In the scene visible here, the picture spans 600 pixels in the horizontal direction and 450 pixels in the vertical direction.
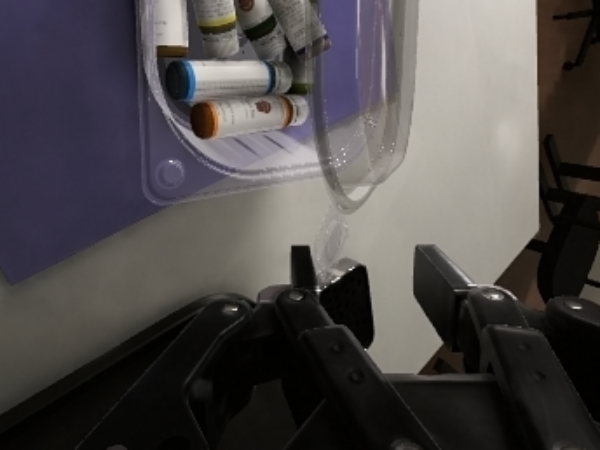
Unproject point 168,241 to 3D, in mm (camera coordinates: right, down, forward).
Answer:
(-84, 7, 257)

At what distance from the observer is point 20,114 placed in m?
0.180

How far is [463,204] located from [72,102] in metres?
0.444

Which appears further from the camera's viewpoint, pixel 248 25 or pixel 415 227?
pixel 415 227

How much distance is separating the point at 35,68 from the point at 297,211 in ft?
0.667

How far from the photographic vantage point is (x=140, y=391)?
0.087 meters

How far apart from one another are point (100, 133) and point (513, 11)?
501 millimetres

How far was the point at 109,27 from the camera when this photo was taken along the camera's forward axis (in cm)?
19.3

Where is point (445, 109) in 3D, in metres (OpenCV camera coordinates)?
(0.152, -0.128, 0.434)

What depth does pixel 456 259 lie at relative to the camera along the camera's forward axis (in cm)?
53.1

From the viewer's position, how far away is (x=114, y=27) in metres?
0.195

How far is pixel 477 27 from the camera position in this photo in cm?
43.6

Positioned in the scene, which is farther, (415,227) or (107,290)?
(415,227)

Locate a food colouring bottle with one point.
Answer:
[260,79]

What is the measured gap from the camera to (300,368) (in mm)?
103

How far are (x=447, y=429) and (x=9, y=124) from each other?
20.7 cm

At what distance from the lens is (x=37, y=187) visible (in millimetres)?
195
